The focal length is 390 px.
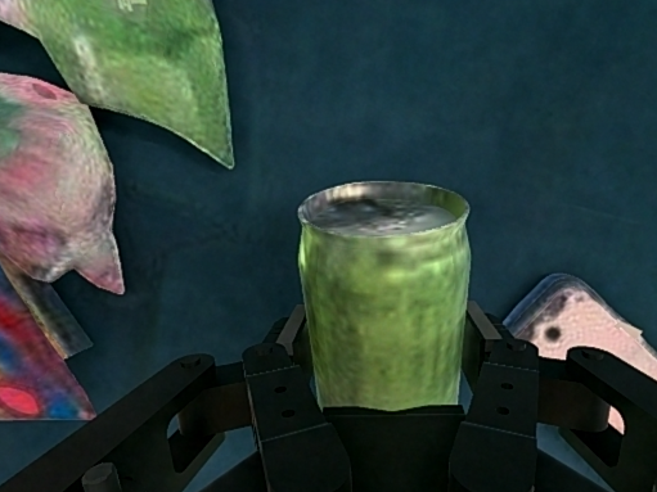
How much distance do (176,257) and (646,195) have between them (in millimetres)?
263

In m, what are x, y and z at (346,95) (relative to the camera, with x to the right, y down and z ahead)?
(0.011, -0.078, 0.217)

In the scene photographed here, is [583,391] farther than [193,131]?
No

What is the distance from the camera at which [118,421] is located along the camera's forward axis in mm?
84

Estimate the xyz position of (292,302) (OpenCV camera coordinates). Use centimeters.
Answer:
(-1.9, 3.4, 22.8)

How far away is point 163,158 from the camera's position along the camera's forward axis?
23.0cm

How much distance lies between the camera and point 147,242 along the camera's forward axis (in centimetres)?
23.4

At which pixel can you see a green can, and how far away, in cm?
[373,243], 10.2 cm

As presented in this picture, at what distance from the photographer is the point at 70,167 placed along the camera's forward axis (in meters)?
0.197

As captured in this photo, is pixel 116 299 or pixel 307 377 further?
pixel 116 299

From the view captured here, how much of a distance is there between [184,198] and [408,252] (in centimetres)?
16.3

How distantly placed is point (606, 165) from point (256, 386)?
21.8 centimetres

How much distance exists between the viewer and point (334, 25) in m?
0.216

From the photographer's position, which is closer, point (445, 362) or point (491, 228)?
point (445, 362)

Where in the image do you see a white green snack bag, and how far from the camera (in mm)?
[167,55], 187 mm

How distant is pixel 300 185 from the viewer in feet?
0.731

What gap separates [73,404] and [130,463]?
0.527 ft

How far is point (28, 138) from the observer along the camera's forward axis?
0.188 m

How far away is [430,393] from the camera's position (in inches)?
4.79
